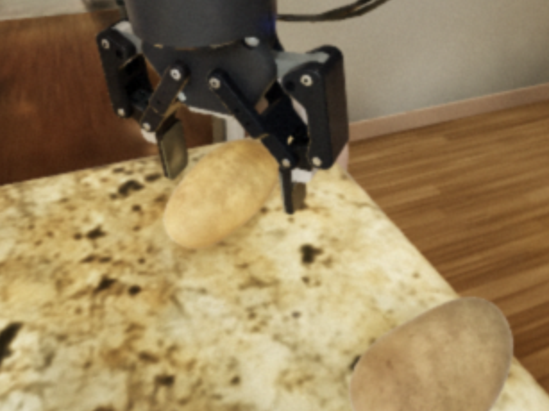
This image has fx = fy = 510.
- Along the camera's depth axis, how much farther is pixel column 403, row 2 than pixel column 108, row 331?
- approx. 157.2 cm
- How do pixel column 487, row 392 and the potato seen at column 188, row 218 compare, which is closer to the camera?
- pixel column 487, row 392
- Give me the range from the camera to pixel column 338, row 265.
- approx. 31.2 cm
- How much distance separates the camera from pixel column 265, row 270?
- approx. 30.8 cm
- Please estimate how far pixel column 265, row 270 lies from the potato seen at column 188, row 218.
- approx. 5.4 cm
